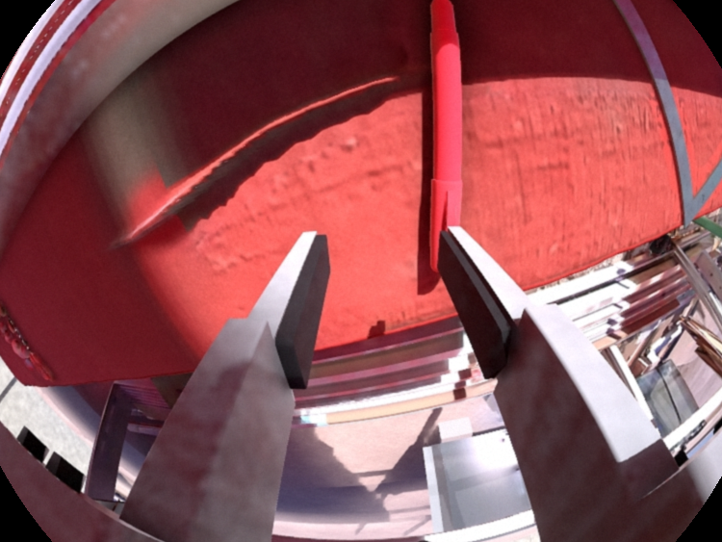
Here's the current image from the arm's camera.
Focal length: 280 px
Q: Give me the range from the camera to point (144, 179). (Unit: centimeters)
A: 11.3 centimeters
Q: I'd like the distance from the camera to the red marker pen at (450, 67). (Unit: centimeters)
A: 8.2 centimeters
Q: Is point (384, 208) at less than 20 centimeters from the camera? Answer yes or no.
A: yes
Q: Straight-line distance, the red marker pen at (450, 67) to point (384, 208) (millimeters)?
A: 65 millimeters
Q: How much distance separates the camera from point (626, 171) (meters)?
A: 0.102 meters
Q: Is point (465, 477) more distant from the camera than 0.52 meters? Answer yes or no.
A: yes
